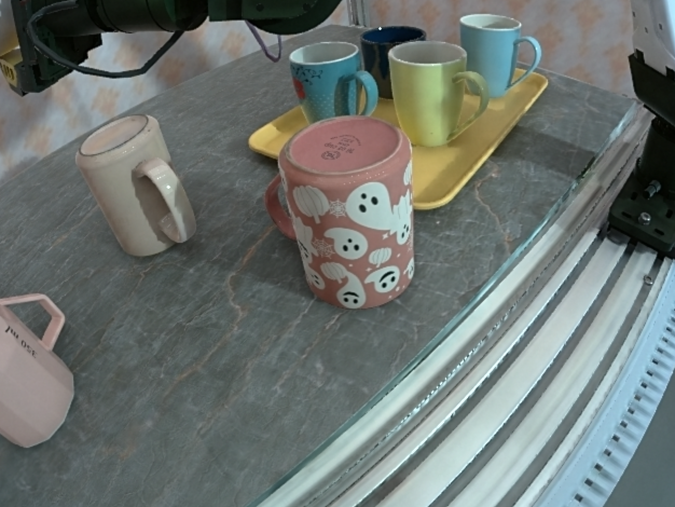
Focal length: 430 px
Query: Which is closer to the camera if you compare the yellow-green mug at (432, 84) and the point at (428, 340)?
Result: Closer: the point at (428, 340)
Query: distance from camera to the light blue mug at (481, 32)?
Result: The light blue mug at (481, 32) sits about 0.460 m away.
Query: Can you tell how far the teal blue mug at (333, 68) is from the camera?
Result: Roughly 0.414 m from the viewpoint.
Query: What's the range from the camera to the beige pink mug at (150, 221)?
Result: Depth: 0.368 m.
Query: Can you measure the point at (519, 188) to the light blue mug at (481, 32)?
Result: About 0.220 m.
